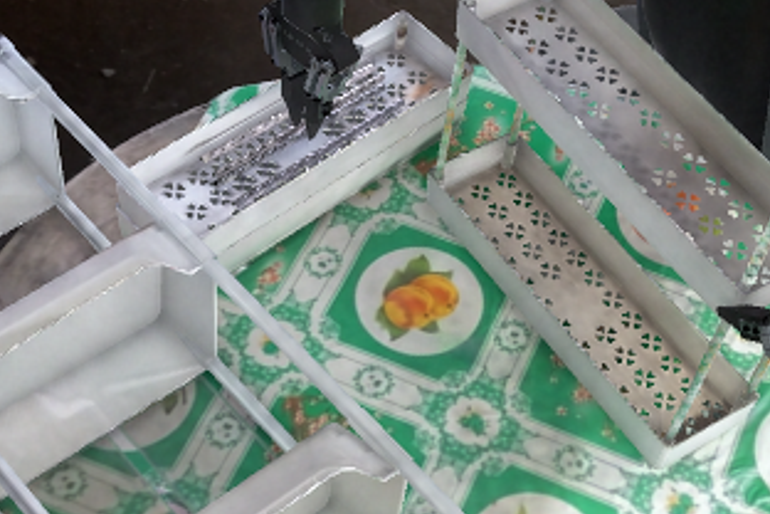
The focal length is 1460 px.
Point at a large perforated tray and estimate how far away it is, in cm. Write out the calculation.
Position in the image: (665, 97)
Edge pixels: (593, 182), (690, 85)
Size in pixels = √((690 - 593)² + (182 - 85)²) = 137 px
Physical size ≈ 10.8 cm
Depth = focal length · physical size / size in pixels = 1460 · 10.8 / 137 = 115.1 cm
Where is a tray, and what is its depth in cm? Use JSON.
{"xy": [425, 53], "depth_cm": 137.5}
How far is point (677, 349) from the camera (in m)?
1.25
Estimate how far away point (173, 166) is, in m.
1.28
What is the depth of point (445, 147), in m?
1.27
